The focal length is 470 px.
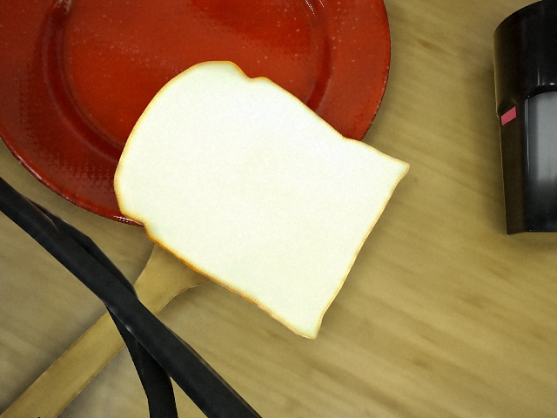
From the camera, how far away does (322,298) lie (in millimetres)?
239

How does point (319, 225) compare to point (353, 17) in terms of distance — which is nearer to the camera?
point (319, 225)

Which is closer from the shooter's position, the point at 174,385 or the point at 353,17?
the point at 174,385

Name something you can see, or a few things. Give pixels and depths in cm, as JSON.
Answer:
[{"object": "white bread slice", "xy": [253, 146], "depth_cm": 24.0}]

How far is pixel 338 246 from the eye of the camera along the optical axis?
242 mm

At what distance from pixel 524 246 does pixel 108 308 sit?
27.7 centimetres

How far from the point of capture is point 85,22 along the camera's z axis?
1.027ft

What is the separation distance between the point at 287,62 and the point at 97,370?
21.9 centimetres

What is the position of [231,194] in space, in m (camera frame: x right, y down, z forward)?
(-0.024, -0.007, 0.237)

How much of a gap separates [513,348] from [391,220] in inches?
4.03

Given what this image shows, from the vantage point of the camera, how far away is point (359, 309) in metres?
0.277

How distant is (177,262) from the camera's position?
24.9cm

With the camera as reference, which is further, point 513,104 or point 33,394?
point 513,104

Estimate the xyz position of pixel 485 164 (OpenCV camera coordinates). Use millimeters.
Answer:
(135, -29, 307)

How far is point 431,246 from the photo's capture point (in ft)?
0.951

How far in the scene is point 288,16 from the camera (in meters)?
0.323

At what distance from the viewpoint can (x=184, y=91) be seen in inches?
9.36

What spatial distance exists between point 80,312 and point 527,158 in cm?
26.8
